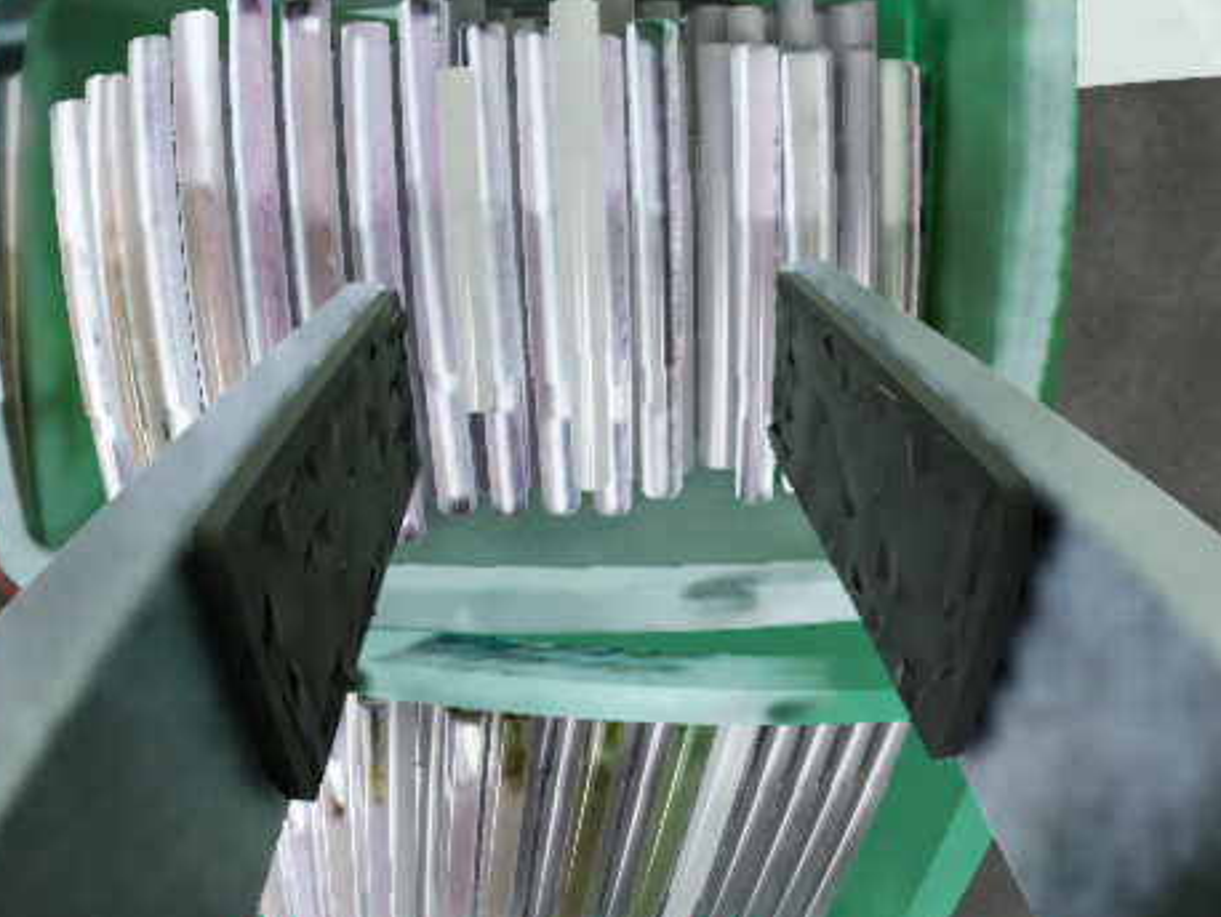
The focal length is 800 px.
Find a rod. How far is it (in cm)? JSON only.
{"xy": [662, 353], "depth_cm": 20.8}
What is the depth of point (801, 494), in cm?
7.9
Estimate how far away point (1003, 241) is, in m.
0.18
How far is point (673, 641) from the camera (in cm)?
24.4
